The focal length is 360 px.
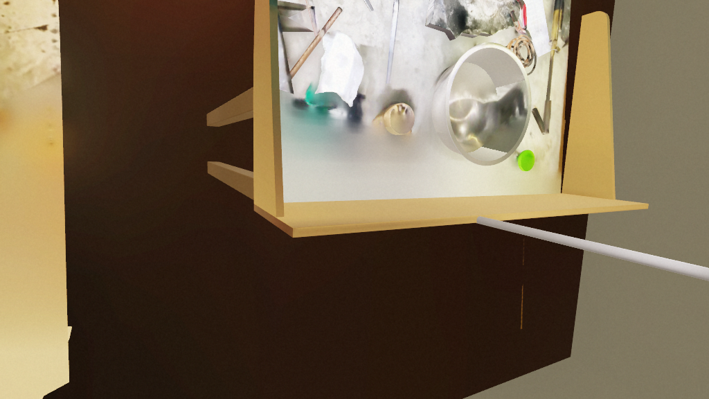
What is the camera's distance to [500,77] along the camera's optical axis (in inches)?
30.89

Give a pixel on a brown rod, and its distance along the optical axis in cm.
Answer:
[321,35], 61.7 cm

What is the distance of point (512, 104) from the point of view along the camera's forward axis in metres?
0.80

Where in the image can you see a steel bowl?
[498, 103]

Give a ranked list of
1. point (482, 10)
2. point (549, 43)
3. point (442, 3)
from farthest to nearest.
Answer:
point (549, 43)
point (482, 10)
point (442, 3)

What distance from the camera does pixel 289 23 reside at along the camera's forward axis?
595 millimetres

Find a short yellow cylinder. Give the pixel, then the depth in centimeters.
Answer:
(399, 113), 69.7 centimeters

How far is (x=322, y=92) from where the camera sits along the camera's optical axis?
634 mm

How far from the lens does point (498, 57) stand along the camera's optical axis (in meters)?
0.74

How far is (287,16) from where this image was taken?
0.59 m

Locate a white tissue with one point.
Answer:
[346,55]

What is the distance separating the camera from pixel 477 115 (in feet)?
2.69

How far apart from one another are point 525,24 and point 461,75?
8.64 inches

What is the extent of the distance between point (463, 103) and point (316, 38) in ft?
1.17

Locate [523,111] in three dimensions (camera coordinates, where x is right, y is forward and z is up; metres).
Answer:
(0.362, 0.780, 0.187)

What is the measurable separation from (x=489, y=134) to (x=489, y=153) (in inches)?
2.64

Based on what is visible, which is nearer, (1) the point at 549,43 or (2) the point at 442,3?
(2) the point at 442,3

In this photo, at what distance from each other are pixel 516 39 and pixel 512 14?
53mm

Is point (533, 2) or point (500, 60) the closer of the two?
point (500, 60)

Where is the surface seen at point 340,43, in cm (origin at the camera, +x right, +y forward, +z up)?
(-2.3, 63.2, 27.1)

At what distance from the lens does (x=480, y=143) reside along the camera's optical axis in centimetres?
81.6
